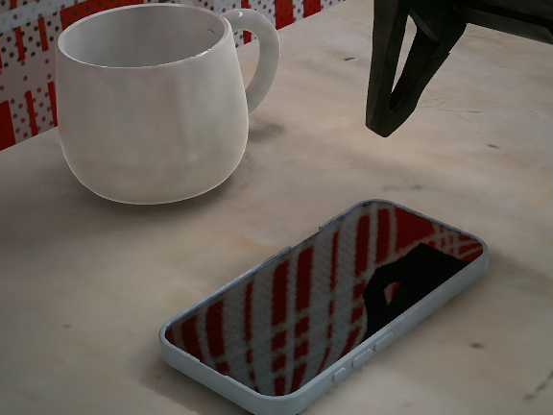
How far off is the white cup @ (141, 75) from whoever took this picture?
1: 0.606 metres
2: 1.559 metres
3: 0.972 metres
4: 0.378 metres
1
How far off is the blue phone case @ (187, 362) from whoever took this picture?
1: 0.241 metres
2: 0.516 metres
2
How far off is the point at (79, 372) from whoever took this picture?
1: 0.533 metres
2: 0.246 metres
1
How far off is the black phone @ (310, 301) from whoever took this picture?
1: 0.548 metres
2: 0.285 metres
3: 0.148 metres
1
How far off is the point at (221, 379) from whoever took this picture?
1: 0.706 metres
2: 1.384 metres
3: 0.988 metres
4: 0.504 metres
4
